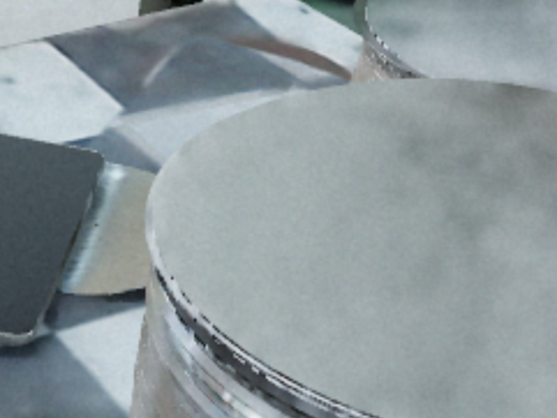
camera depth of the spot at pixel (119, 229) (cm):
73.5
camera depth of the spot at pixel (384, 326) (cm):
43.1
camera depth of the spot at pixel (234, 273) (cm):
44.5
